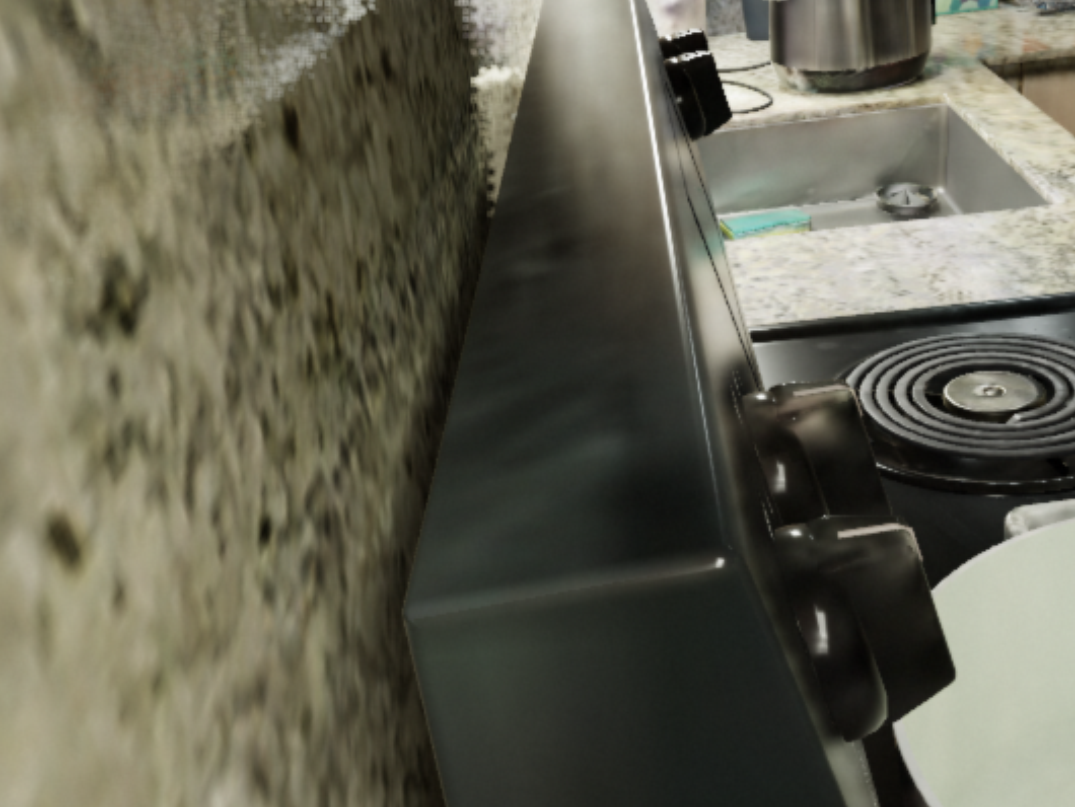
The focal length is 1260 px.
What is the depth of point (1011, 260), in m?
1.22
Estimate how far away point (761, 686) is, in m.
0.22
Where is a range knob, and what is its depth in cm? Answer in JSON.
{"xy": [903, 657], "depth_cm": 28.4}
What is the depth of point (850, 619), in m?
0.27
